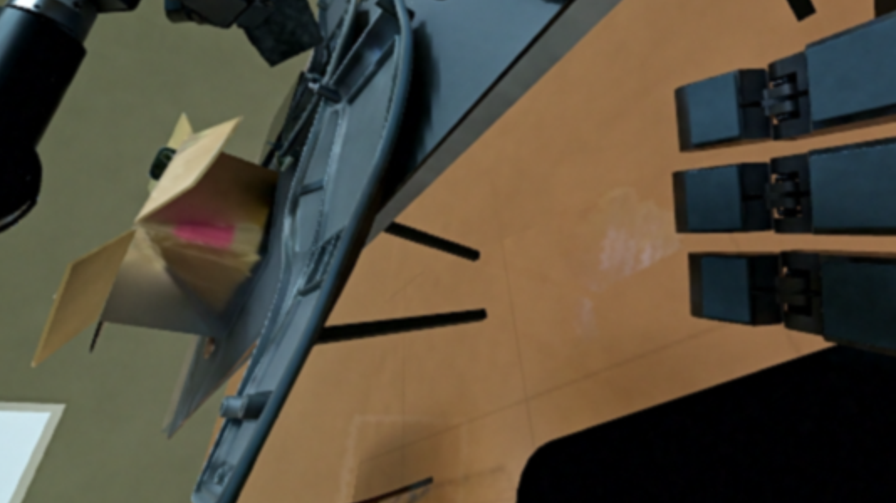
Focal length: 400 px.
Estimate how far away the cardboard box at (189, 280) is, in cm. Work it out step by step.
Physical span ≈ 14.3 cm
Edge pixels: (124, 231), (236, 316)
Span in the image = √((236 − 124)² + (316 − 231)²) = 141 px
Distance = focal length × physical span / span in the image = 400 × 14.3 / 141 = 40.6 cm
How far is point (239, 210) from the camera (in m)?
0.46
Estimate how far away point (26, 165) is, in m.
0.22
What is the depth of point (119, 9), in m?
0.32
